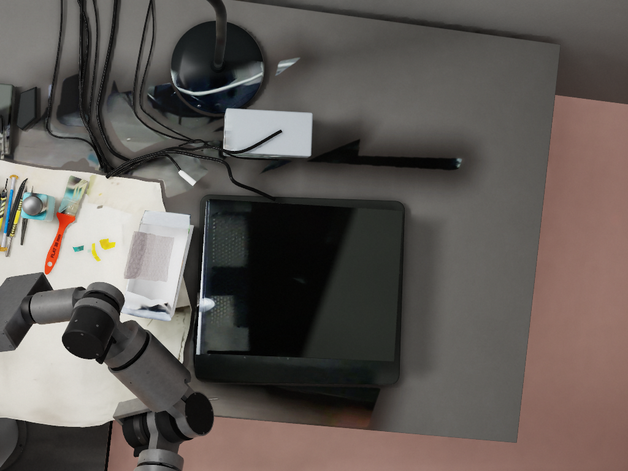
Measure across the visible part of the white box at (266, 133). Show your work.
True size: about 17.0 cm
Edges: (223, 131), (312, 136)
Size in the image = sqrt((312 - 223)^2 + (136 - 131)^2) = 89 px
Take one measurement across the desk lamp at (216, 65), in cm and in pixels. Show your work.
True size: about 18.7 cm
Edges: (187, 30), (247, 103)
Size in the image = sqrt((247 - 187)^2 + (103 - 30)^2) = 94 px
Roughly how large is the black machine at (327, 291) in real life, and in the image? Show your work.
True size: about 40.1 cm
Edges: (197, 288), (402, 294)
Size in the image = sqrt((402 - 197)^2 + (294 - 288)^2) = 205 px
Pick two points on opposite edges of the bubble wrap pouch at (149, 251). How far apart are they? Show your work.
True size: about 8.6 cm
Edges: (145, 279), (152, 235)
Size in the image = sqrt((152 - 145)^2 + (279 - 235)^2) = 45 px
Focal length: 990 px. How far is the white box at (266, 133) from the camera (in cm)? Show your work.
Distance = focal length * true size / size in the image = 990 * 17.0 / 89 = 189.1 cm
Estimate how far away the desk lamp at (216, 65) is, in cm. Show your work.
Distance = focal length * true size / size in the image = 990 * 18.7 / 94 = 196.9 cm
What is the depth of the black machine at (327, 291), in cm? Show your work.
Distance = focal length * true size / size in the image = 990 * 40.1 / 205 = 193.7 cm
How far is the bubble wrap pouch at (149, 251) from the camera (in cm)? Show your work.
Distance = focal length * true size / size in the image = 990 * 8.6 / 45 = 189.2 cm
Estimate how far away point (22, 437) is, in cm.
233.4
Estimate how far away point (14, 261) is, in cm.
196.6
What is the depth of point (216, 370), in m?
2.000
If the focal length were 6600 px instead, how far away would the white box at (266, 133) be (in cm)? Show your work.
Distance = focal length * true size / size in the image = 6600 * 17.0 / 89 = 1260.7 cm
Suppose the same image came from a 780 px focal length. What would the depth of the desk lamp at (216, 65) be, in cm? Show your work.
Distance = focal length * true size / size in the image = 780 * 18.7 / 94 = 155.2 cm
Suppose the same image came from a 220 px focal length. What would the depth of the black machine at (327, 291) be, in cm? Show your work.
Distance = focal length * true size / size in the image = 220 * 40.1 / 205 = 43.0 cm
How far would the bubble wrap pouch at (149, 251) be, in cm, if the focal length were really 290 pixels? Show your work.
Distance = focal length * true size / size in the image = 290 * 8.6 / 45 = 55.4 cm
